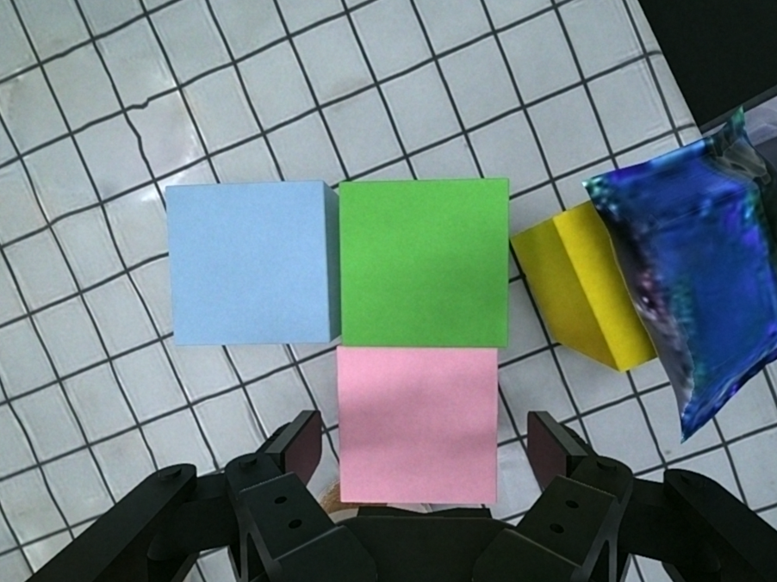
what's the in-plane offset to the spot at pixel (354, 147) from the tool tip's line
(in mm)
Slide 43 millimetres to the left and 145 millimetres up.
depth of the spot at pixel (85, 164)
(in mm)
215 millimetres, roughly.
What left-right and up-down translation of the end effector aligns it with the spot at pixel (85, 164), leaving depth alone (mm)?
I'd say 217 millimetres to the left and 137 millimetres up.
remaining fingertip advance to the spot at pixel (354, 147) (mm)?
68 millimetres.
